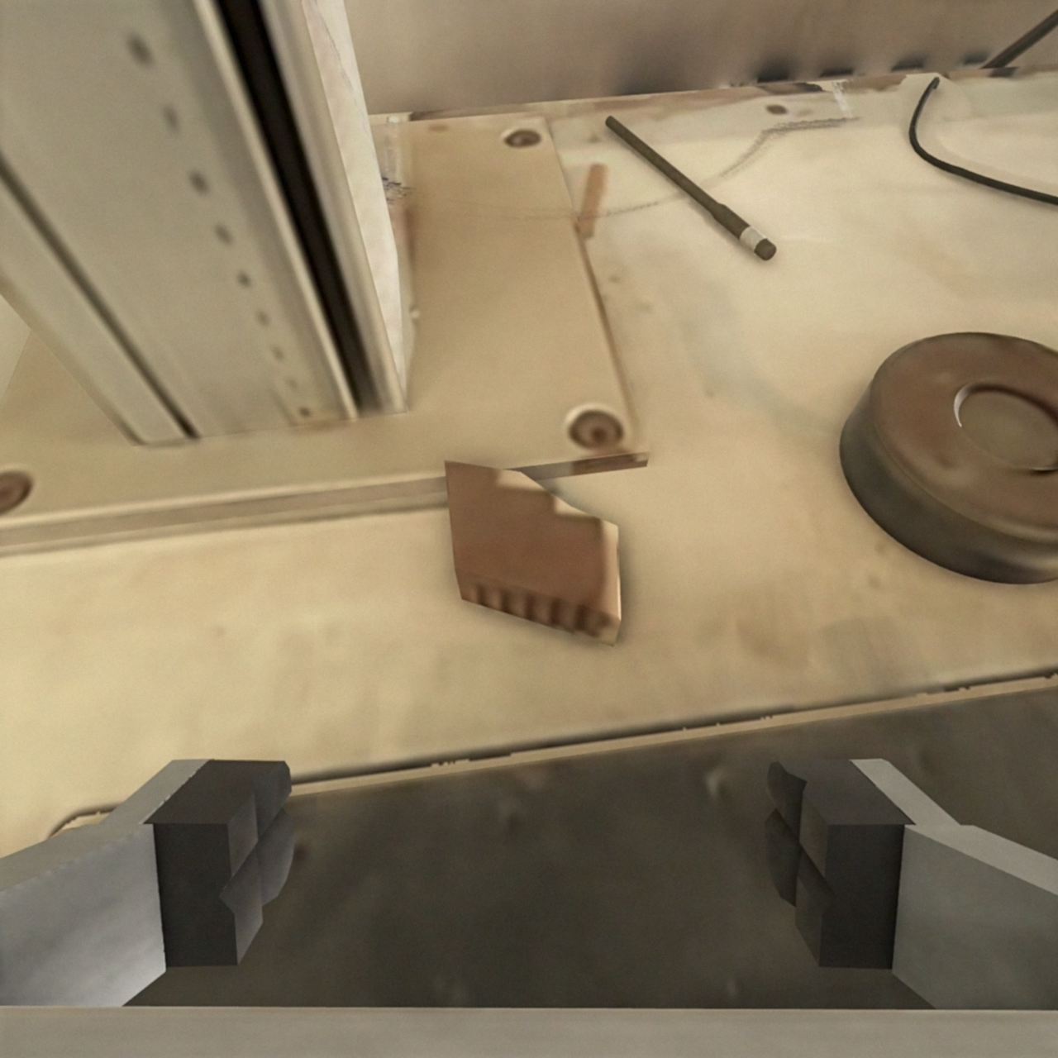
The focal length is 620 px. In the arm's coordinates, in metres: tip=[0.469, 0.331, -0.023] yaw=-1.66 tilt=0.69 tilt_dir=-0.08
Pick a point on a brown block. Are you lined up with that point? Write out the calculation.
Brown block: at (558, 586)
Spot straight below the gripper: (531, 831)
Error right in the picture ≈ 0.007 m
Error up in the picture ≈ 0.048 m
Picture right, in the arm's axes = (cos(yaw), sin(yaw)) = (cos(-1.66), sin(-1.66)) = (-0.089, -0.996)
Picture up, in the arm's axes = (-sin(yaw), cos(yaw)) = (0.996, -0.089)
Move = error right × picture right + error up × picture up = 0.007 × (-0.089, -0.996) + 0.048 × (0.996, -0.089) = (0.047, -0.011) m
Goal = tip + move = (0.469, 0.331) + (0.047, -0.011) = (0.516, 0.320) m
Distance to move = √(0.047² + (-0.011)²) = 0.048 m
Lined up (within 0.02 m)? 0.048 ≥ 0.02, so no
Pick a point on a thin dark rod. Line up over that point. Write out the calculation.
Thin dark rod: at (739, 224)
Spot straight below the gripper: (531, 831)
Error right in the picture ≈ 0.076 m
Error up in the picture ≈ 0.199 m
Picture right, in the arm's axes = (cos(yaw), sin(yaw)) = (cos(-1.66), sin(-1.66)) = (-0.089, -0.996)
Picture up, in the arm's axes = (-sin(yaw), cos(yaw)) = (0.996, -0.089)
Move = error right × picture right + error up × picture up = 0.076 × (-0.089, -0.996) + 0.199 × (0.996, -0.089) = (0.191, -0.093) m
Goal = tip + move = (0.469, 0.331) + (0.191, -0.093) = (0.660, 0.238) m
Distance to move = √(0.191² + (-0.093)²) = 0.212 m
Lined up before the move (within 0.02 m)? 0.212 ≥ 0.02, so no
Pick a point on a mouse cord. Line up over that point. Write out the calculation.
Mouse cord: at (979, 177)
Spot straight below the gripper: (531, 831)
Error right in the picture ≈ 0.176 m
Error up in the picture ≈ 0.232 m
Picture right, in the arm's axes = (cos(yaw), sin(yaw)) = (cos(-1.66), sin(-1.66)) = (-0.089, -0.996)
Picture up, in the arm's axes = (-sin(yaw), cos(yaw)) = (0.996, -0.089)
Move = error right × picture right + error up × picture up = 0.176 × (-0.089, -0.996) + 0.232 × (0.996, -0.089) = (0.215, -0.196) m
Goal = tip + move = (0.469, 0.331) + (0.215, -0.196) = (0.684, 0.135) m
Distance to move = √(0.215² + (-0.196)²) = 0.291 m
Lined up before the move (within 0.02 m)? 0.291 ≥ 0.02, so no
